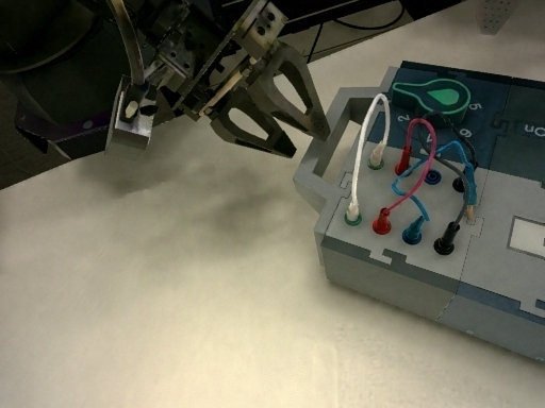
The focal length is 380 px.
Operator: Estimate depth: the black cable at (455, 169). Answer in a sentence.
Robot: The black cable at (455, 169) sits about 23.0cm away.
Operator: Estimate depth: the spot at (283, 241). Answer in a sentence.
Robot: The spot at (283, 241) sits about 39.7cm away.
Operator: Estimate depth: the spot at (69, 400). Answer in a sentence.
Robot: The spot at (69, 400) sits about 35.3cm away.
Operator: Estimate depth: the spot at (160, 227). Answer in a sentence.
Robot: The spot at (160, 227) sits about 43.4cm away.
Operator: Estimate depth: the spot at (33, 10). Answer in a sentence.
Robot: The spot at (33, 10) sits about 33.9cm away.
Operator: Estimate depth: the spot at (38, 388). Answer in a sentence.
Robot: The spot at (38, 388) sits about 36.3cm away.
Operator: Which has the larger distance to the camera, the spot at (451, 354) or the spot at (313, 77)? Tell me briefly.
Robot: Farther: the spot at (313, 77)
